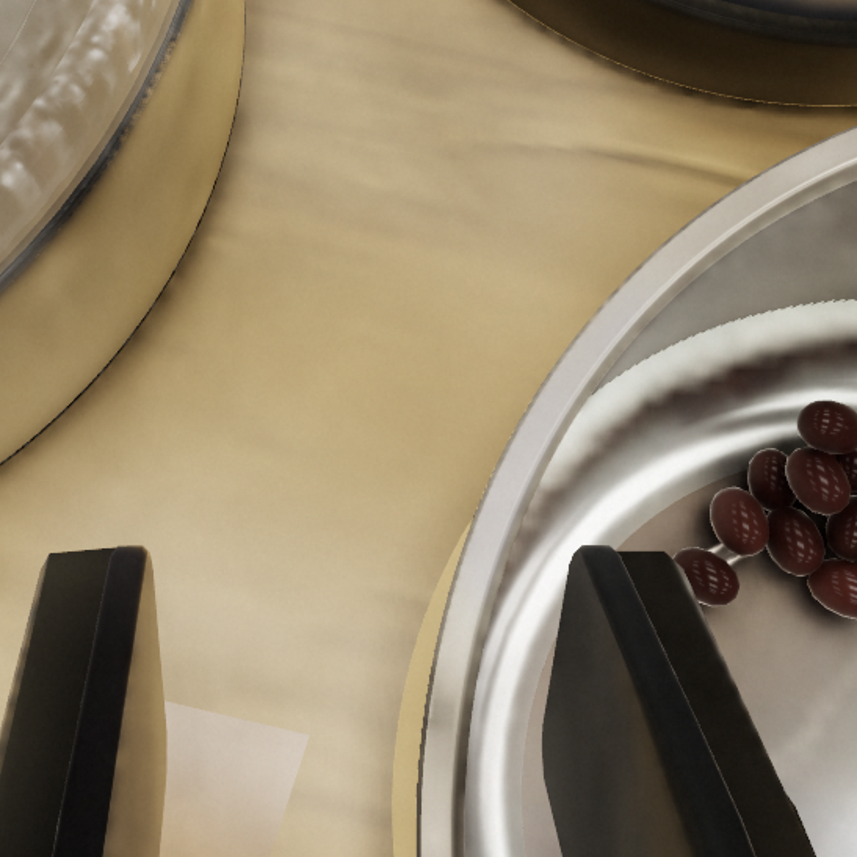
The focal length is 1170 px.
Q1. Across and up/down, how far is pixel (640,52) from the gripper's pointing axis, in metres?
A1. Go 0.041 metres right and 0.020 metres up.

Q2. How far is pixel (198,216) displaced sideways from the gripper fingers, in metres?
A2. Maybe 0.017 metres left.

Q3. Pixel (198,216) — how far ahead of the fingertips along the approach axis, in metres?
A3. 0.080 metres forward.

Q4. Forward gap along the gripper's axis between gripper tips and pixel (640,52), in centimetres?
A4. About 9.2 centimetres, forward only.

